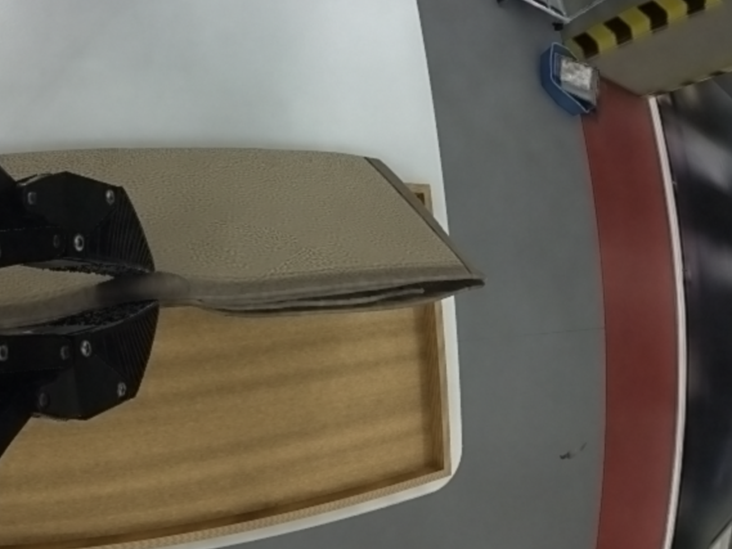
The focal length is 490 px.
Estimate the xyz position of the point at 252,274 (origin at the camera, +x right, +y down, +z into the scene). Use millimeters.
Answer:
(-55, 0, 233)

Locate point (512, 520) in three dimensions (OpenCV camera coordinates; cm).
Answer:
(53.8, 86.9, 154.6)

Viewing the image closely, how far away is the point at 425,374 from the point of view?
0.424m

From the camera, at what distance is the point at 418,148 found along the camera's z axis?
45.5 cm

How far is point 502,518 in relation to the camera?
1521 mm

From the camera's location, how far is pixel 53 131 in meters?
0.296

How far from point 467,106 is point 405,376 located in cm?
140.8

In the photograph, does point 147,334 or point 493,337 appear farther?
point 493,337

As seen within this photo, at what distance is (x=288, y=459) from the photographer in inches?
13.97

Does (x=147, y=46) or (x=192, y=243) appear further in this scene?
(x=147, y=46)

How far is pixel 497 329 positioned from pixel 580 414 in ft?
1.994

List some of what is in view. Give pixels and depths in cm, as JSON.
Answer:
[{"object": "blue bin", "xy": [548, 80], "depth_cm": 180.0}, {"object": "wooden tray wall", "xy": [268, 517], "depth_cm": 32.4}]

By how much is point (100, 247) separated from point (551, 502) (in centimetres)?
193.4

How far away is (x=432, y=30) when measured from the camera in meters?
1.577

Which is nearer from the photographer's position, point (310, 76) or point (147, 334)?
point (147, 334)

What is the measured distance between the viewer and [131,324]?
154 mm

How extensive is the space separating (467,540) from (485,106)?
1502 millimetres

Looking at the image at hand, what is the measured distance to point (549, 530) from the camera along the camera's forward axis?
1.650m
